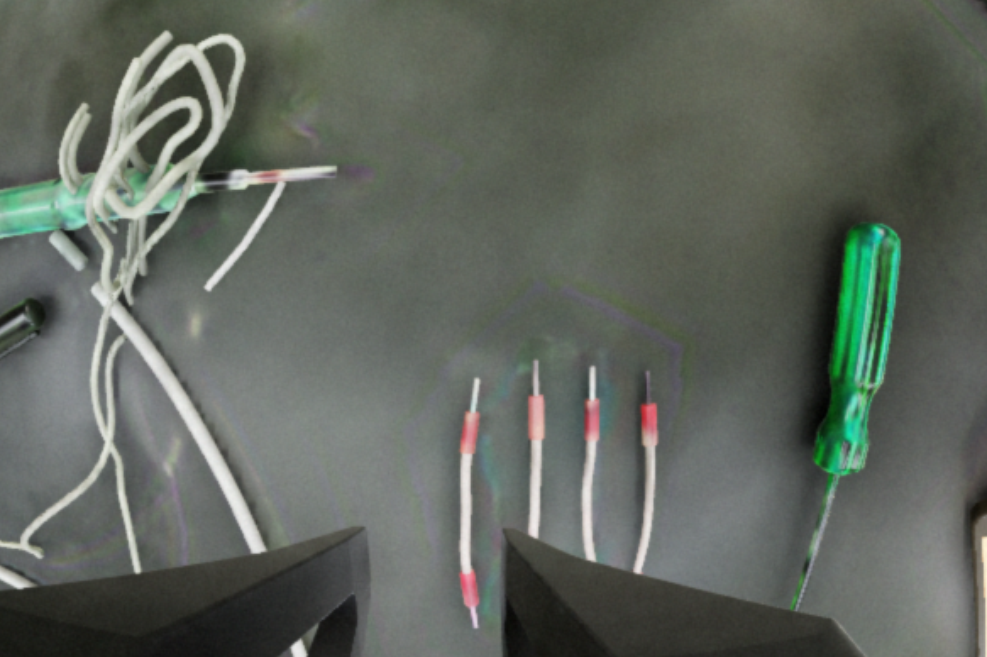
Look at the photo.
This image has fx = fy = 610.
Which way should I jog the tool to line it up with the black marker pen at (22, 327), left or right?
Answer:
Left.
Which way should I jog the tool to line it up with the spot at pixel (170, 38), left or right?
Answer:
Left.
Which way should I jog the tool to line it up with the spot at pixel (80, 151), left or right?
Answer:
Left.
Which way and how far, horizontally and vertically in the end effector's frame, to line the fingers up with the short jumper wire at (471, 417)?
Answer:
Right by 0.007m and up by 0.015m.
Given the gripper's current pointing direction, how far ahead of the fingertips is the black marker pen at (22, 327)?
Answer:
~0.036m.
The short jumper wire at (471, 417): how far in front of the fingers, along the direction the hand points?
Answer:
~0.041m.
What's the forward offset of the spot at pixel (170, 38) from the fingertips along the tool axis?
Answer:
~0.025m.
